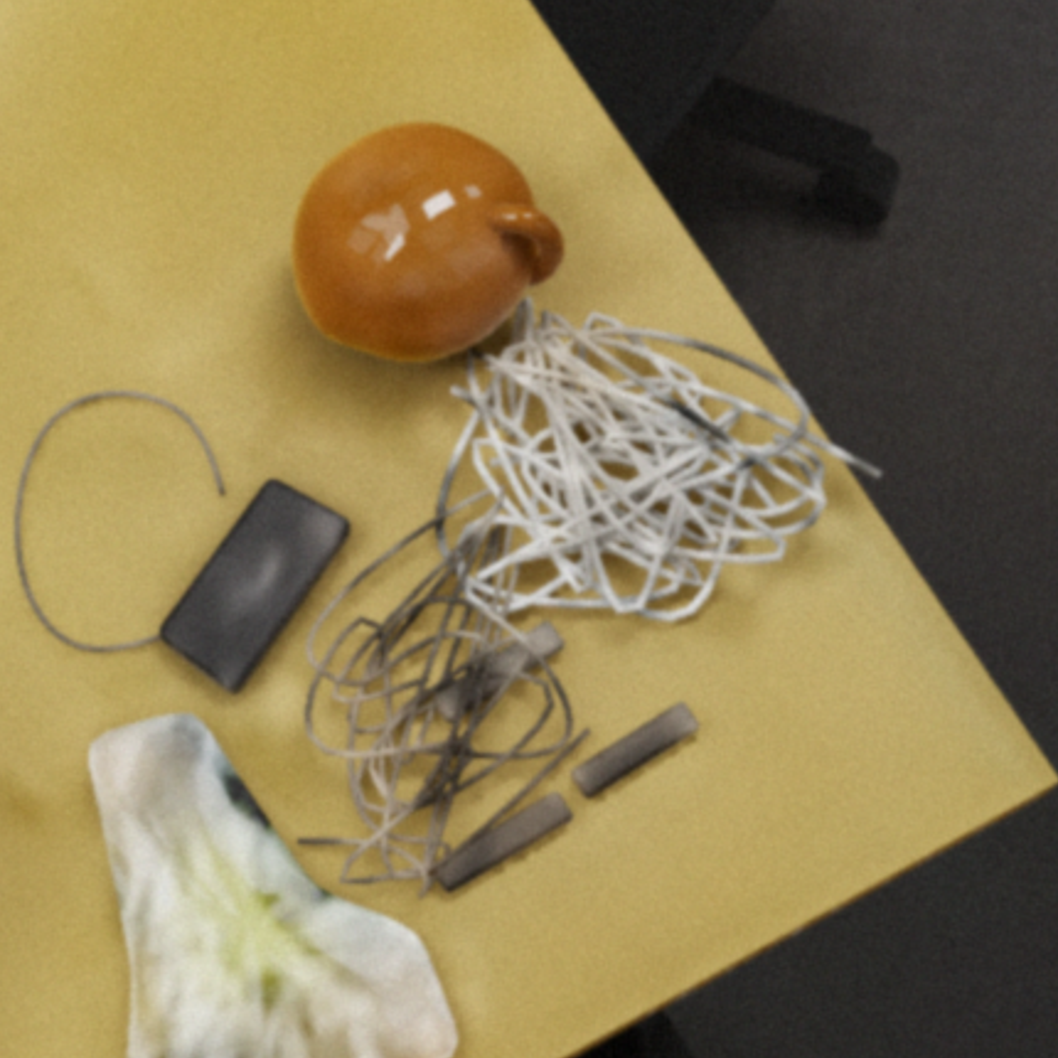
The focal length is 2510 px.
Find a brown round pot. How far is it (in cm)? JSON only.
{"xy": [421, 232], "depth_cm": 106.1}
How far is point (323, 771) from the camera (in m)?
1.067
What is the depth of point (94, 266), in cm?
115.7
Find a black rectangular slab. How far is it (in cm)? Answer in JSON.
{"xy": [234, 636], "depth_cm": 107.5}
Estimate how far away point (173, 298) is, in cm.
115.0
